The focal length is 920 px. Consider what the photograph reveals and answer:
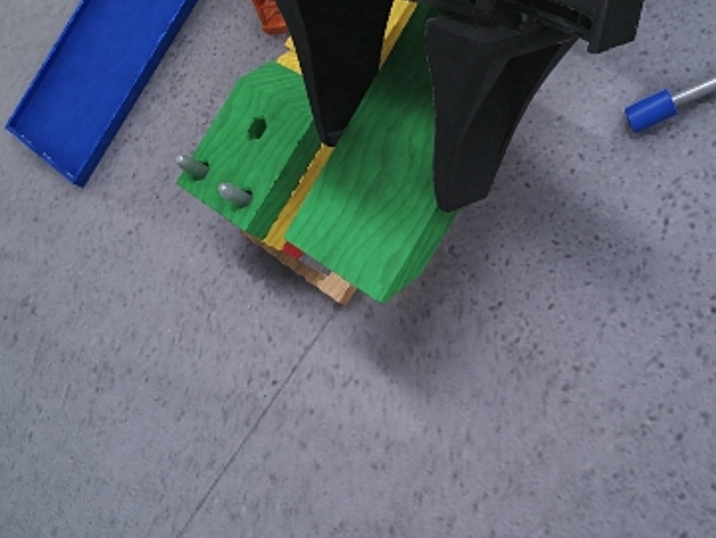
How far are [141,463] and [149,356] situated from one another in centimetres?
6.1

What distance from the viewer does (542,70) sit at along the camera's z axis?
296 mm

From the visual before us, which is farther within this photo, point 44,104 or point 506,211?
point 44,104

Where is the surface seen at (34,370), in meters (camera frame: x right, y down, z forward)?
(-0.201, 0.063, 0.582)

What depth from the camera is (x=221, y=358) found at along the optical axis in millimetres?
500

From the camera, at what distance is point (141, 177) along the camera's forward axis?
58.2 centimetres

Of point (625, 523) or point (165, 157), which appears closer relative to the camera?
point (625, 523)

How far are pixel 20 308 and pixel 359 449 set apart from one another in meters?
0.29

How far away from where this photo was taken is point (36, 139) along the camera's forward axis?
0.65 metres

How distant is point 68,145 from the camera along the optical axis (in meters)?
0.62

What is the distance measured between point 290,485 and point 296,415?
0.03 meters

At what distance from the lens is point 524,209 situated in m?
0.43

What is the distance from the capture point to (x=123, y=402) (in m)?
0.53

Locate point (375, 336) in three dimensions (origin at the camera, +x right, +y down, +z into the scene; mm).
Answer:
(9, 33, 450)

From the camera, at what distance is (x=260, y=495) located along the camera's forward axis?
459 mm

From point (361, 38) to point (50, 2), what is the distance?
435 millimetres

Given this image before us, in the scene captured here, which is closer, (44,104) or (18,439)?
(18,439)
